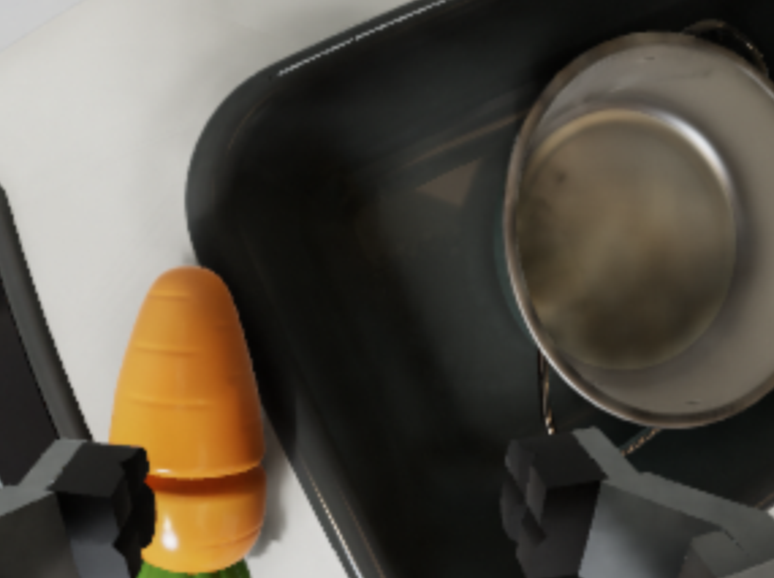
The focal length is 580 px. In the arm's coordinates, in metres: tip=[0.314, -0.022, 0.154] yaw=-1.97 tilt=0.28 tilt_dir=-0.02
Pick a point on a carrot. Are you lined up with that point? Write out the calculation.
Carrot: pixel (202, 378)
Going straight down, the gripper lands at: (356, 383)
Gap right in the image ≈ -0.028 m
Gap up in the image ≈ 0.013 m
Image right, in the arm's axes = (cos(yaw), sin(yaw)) = (cos(-1.97), sin(-1.97)) = (-0.389, -0.921)
Image up, in the arm's axes = (-sin(yaw), cos(yaw)) = (0.921, -0.389)
Move = gap right × image right + gap up × image up = -0.028 × (-0.389, -0.921) + 0.013 × (0.921, -0.389) = (0.023, 0.021) m
New position = tip + move = (0.314, -0.022) + (0.023, 0.021) = (0.337, -0.001) m
Length of the move = √(0.023² + 0.021²) = 0.031 m
Lined up (within 0.02 m)? 0.031 ≥ 0.02, so no
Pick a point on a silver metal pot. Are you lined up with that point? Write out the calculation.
Silver metal pot: pixel (655, 291)
Going straight down, the gripper lands at: (356, 383)
Gap right in the image ≈ 0.112 m
Gap up in the image ≈ 0.025 m
Image right, in the arm's axes = (cos(yaw), sin(yaw)) = (cos(-1.97), sin(-1.97)) = (-0.389, -0.921)
Image up, in the arm's axes = (-sin(yaw), cos(yaw)) = (0.921, -0.389)
Move = gap right × image right + gap up × image up = 0.112 × (-0.389, -0.921) + 0.025 × (0.921, -0.389) = (-0.021, -0.113) m
New position = tip + move = (0.314, -0.022) + (-0.021, -0.113) = (0.293, -0.135) m
Length of the move = √((-0.021)² + (-0.113)²) = 0.115 m
Lined up (within 0.02 m)? 0.115 ≥ 0.02, so no
